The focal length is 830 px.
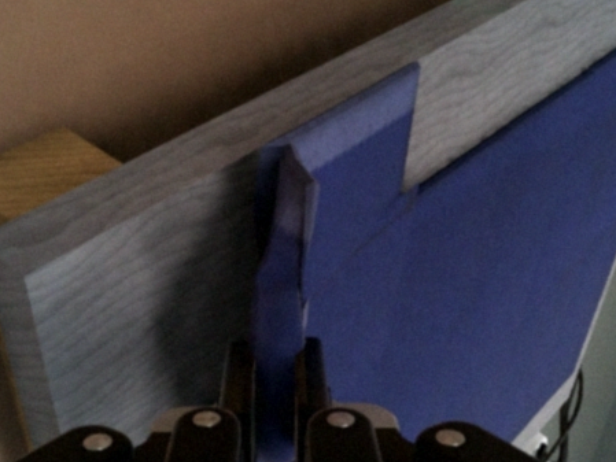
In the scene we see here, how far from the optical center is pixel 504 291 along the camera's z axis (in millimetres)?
435

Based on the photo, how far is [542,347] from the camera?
1.816 feet

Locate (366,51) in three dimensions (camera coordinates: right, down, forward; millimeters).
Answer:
(19, -59, 273)

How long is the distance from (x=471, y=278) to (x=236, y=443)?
0.264m

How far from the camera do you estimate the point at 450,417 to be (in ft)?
1.524

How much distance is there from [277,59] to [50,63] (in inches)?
4.31

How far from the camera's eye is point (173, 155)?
22.1 cm

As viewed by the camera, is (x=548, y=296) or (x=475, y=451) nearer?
(x=475, y=451)

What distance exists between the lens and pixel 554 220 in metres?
0.446

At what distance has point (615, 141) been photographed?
0.466 meters

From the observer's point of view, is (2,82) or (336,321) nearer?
(2,82)

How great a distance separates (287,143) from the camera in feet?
0.681

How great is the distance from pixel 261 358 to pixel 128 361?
60 millimetres

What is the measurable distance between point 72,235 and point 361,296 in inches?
5.17

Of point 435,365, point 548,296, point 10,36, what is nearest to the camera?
point 10,36

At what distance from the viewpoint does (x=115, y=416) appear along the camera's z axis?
23.0cm

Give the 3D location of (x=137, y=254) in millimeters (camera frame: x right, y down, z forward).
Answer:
(-43, 6, 207)

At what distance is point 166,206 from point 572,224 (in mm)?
327

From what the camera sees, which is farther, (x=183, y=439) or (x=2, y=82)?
(x=2, y=82)

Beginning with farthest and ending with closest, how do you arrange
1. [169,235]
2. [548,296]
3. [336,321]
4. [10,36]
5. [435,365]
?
[548,296] > [435,365] > [336,321] > [10,36] > [169,235]

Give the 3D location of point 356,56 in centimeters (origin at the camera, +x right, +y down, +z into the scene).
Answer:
(1.6, -5.7, 27.0)

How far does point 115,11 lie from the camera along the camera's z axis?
0.264 m

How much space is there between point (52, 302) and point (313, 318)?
0.103 metres
